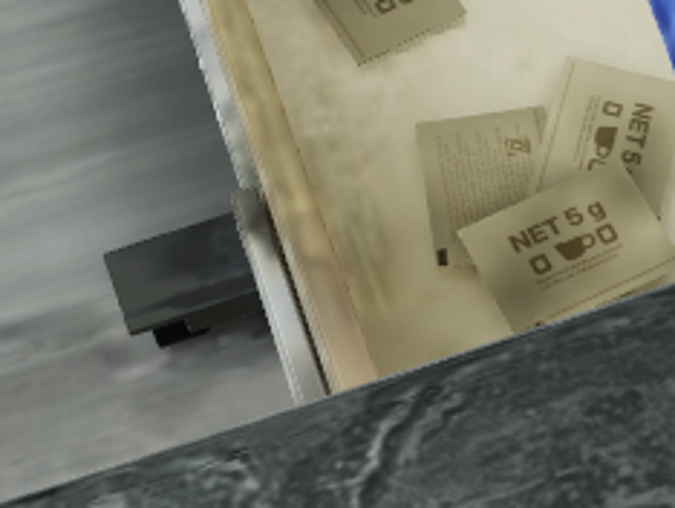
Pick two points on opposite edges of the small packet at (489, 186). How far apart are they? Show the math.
True span ~ 3.6 cm
Opposite edges: (427, 196), (530, 181)
Apparent span = sqrt((530 - 427)**2 + (196 - 181)**2) = 104 px
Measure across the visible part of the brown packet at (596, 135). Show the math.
True span ~ 4.5 cm
Opposite edges: (545, 124), (671, 153)
Apparent span = sqrt((671 - 545)**2 + (153 - 124)**2) = 129 px
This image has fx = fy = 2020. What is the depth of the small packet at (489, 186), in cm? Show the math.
Distance = focal length * true span / apparent span = 2020 * 3.6 / 104 = 69.9 cm
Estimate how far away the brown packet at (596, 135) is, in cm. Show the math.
Distance = focal length * true span / apparent span = 2020 * 4.5 / 129 = 70.5 cm
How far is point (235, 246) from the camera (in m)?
1.443
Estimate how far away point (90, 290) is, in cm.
151.9
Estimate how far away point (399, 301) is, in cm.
67.3
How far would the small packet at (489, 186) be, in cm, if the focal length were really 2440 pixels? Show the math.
Distance = focal length * true span / apparent span = 2440 * 3.6 / 104 = 84.5 cm
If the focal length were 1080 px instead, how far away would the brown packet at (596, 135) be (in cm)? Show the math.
Distance = focal length * true span / apparent span = 1080 * 4.5 / 129 = 37.7 cm
